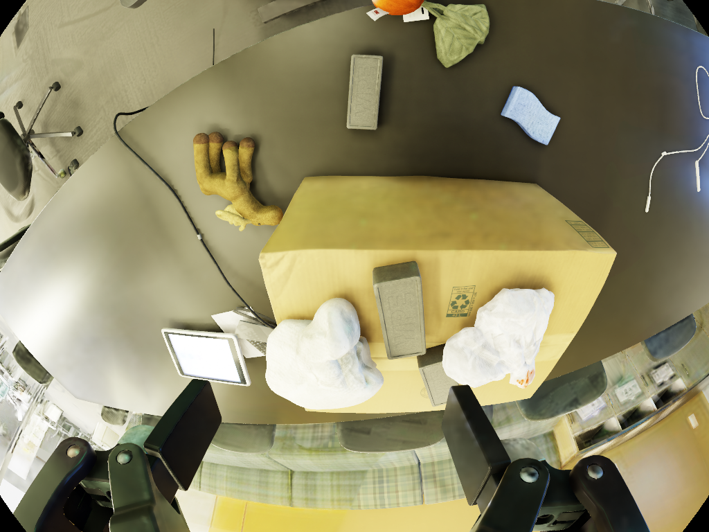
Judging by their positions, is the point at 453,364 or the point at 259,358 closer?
the point at 453,364

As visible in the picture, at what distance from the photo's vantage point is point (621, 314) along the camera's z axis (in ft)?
2.330

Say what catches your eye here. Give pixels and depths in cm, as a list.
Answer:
- brown plush toy [206,172]: 46.9 cm
- grey long block [361,83]: 39.5 cm
- dark grey block [395,286]: 29.2 cm
- white knotted plastic bag [512,330]: 29.3 cm
- tablet [205,357]: 77.0 cm

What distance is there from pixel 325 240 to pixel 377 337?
0.149 m

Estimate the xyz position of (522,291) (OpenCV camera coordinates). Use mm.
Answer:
(193, 30, 296)

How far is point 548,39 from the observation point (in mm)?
329

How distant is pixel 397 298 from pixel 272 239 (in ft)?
0.522

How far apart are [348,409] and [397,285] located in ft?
1.057

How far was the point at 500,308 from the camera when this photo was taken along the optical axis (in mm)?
290

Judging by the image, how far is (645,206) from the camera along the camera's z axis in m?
0.487

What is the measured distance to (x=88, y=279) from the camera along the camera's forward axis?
2.294 feet

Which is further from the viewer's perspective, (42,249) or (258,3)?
(258,3)

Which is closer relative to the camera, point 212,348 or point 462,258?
point 462,258

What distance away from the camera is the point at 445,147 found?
0.476m

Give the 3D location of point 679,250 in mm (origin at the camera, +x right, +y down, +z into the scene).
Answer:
(1124, -54, 547)

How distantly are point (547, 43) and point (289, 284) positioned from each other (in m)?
0.601

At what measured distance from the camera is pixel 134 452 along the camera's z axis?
0.049 meters

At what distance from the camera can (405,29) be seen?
359 millimetres
